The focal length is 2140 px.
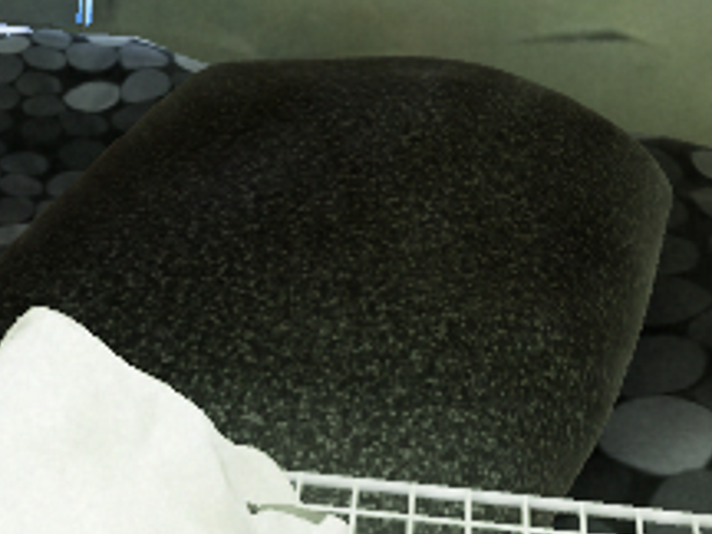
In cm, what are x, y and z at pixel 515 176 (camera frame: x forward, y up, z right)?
(168.9, 7.1, 12.6)

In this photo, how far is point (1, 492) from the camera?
2.755 feet

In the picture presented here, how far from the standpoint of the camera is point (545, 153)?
68.34 inches

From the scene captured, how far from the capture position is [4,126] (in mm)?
1965

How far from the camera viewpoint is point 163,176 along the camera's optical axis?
1.648 meters

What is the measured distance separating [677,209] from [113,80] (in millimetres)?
551

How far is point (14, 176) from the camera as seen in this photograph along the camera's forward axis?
1.906m

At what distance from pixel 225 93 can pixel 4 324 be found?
38.2 centimetres

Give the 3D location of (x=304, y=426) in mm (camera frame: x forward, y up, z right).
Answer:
(1436, -108, -34)

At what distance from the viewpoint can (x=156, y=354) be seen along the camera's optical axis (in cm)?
146.6

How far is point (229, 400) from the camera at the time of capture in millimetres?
1444

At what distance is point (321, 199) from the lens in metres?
1.612

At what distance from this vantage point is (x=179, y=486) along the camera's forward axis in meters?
0.854

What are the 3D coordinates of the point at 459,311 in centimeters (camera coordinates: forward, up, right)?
(152.7, -3.2, 7.4)
